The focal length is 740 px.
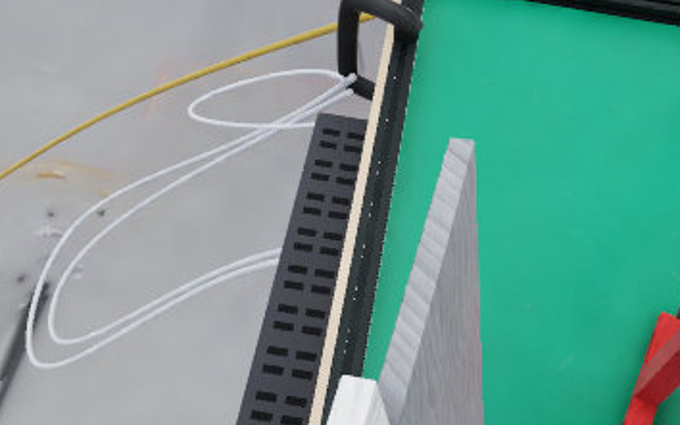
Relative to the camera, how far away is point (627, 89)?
24.95 inches

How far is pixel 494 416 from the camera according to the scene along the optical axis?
0.458 metres

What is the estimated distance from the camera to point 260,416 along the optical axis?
0.482m

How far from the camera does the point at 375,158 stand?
561mm

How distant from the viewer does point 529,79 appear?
0.636 metres

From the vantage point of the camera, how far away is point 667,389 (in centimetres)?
43.4

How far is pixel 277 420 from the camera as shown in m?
0.481

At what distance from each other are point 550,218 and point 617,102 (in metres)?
0.143

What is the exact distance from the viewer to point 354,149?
2.029 feet

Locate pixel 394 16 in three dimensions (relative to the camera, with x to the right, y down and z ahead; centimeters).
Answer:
(4.6, -15.6, 62.1)

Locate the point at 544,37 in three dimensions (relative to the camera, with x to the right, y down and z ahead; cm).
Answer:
(18.3, -15.4, 66.8)

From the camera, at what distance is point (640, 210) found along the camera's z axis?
0.558 m

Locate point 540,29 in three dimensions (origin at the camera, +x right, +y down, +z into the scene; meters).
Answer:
(0.181, -0.162, 0.674)
